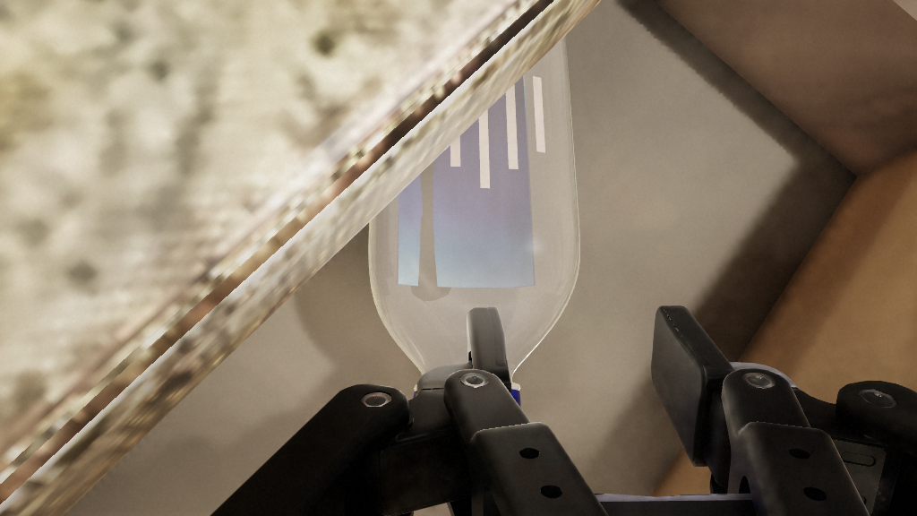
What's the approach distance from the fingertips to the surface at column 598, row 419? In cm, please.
4.2cm
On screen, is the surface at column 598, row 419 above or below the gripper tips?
below
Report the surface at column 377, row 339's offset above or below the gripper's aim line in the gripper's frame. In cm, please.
2.0cm down
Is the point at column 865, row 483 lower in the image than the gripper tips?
yep
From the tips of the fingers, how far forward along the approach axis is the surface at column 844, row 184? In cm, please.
12.1cm
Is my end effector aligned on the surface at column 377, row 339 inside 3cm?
nope
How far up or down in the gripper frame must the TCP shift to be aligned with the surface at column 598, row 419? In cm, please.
4.9cm down
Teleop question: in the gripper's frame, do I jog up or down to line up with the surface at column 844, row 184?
up
